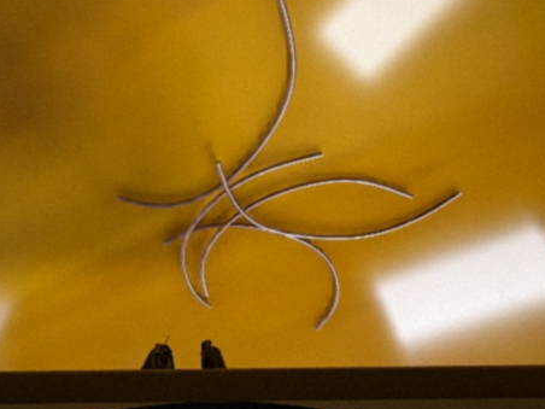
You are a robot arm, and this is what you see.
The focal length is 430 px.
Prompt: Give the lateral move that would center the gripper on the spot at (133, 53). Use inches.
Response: left by 0.5 inches

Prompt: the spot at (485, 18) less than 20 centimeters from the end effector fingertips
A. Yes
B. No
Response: A

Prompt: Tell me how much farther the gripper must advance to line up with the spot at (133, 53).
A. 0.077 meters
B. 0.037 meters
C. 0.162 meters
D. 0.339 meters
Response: B

